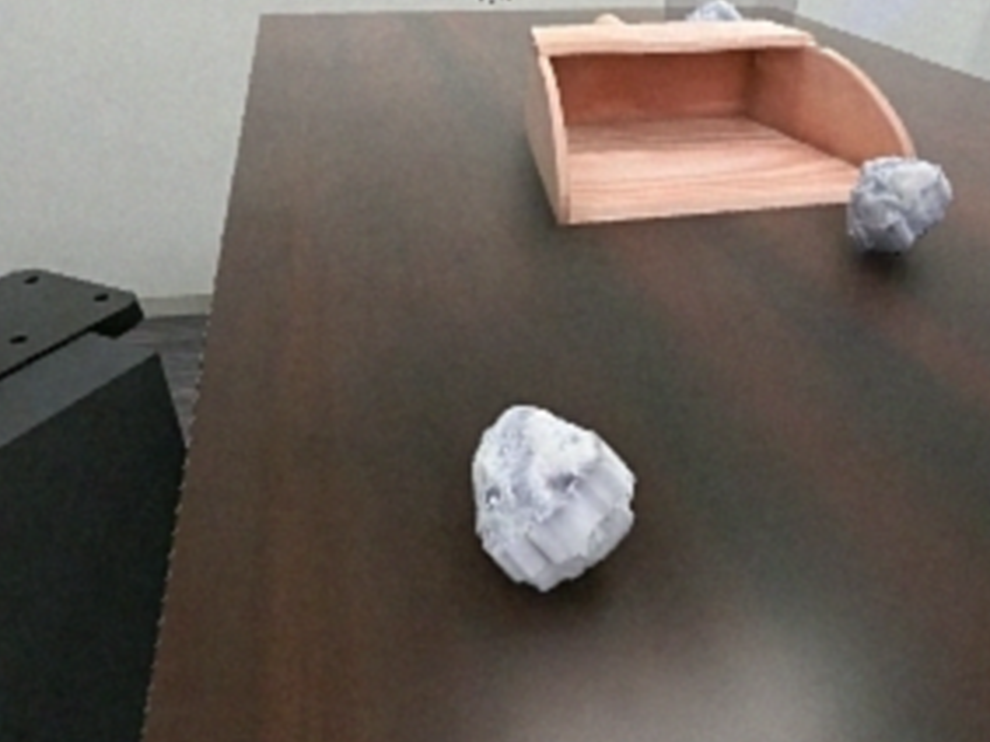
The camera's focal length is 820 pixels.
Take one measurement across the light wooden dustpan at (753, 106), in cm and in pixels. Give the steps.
Real size ≈ 20.3 cm
Edge pixels: (524, 124), (884, 96)
Apparent size = √((884 − 524)² + (124 − 96)²) = 361 px
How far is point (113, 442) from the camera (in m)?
0.304
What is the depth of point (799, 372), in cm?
30.3
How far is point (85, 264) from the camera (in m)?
1.778
